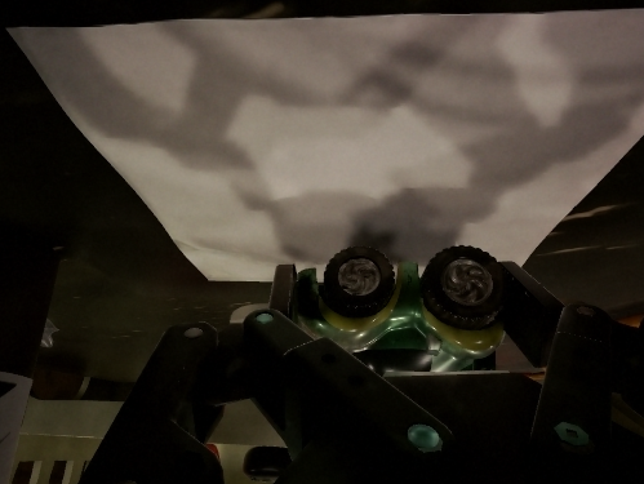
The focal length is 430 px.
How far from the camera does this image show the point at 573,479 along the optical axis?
70mm

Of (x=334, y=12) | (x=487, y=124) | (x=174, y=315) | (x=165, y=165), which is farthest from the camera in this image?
(x=174, y=315)

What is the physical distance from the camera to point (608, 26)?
0.308 ft

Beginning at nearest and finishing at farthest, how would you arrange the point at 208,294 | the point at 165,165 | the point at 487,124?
the point at 487,124
the point at 165,165
the point at 208,294

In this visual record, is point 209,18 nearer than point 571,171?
Yes

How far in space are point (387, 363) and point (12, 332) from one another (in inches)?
6.46

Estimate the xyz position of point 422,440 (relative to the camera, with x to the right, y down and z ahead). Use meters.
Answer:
(0.017, 0.033, 0.073)

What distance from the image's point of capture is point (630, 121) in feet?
0.395

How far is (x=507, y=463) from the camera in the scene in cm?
7.6

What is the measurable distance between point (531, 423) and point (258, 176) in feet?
0.355

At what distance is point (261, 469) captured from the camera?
396mm

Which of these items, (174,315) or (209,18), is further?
(174,315)

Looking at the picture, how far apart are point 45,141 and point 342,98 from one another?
0.099 metres

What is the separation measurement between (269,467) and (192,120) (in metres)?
0.363

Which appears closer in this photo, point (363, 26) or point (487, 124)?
point (363, 26)

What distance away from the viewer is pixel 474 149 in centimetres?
13.3

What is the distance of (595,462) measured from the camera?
7.0 cm

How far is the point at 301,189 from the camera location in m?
0.157

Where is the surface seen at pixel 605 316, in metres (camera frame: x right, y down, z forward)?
(0.078, 0.020, 0.119)

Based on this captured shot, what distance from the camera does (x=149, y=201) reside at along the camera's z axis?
169 millimetres

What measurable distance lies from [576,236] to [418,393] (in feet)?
0.435

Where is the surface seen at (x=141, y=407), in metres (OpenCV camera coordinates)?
(-0.036, 0.033, 0.087)

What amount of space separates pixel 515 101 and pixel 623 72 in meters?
0.024
